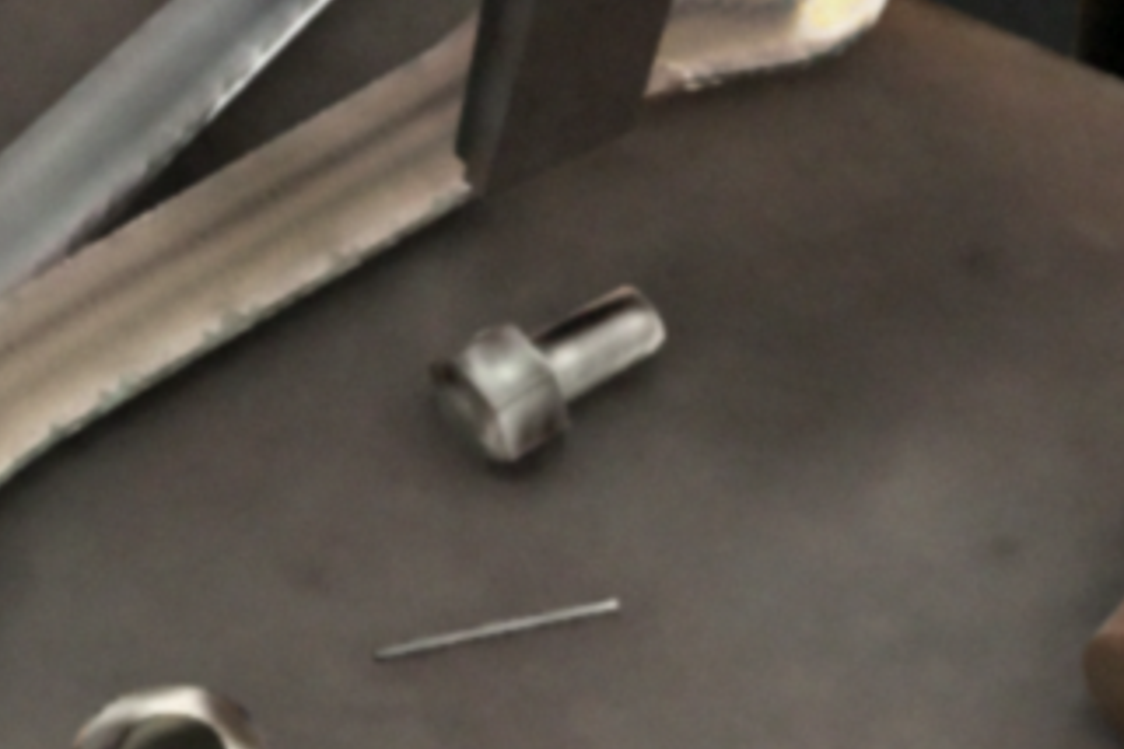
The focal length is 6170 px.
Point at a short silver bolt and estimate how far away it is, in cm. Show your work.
Position in the image: (516, 390)
Endpoints: (448, 426), (649, 301)
Size in the image = √((649 - 448)² + (426 - 301)²) = 237 px
Physical size ≈ 2.9 cm
Depth = focal length · physical size / size in the image = 6170 · 2.9 / 237 = 75.5 cm
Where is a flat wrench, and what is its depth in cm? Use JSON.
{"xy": [89, 334], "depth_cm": 75.1}
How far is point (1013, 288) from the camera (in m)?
0.76
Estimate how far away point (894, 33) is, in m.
0.79
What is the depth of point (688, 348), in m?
0.76
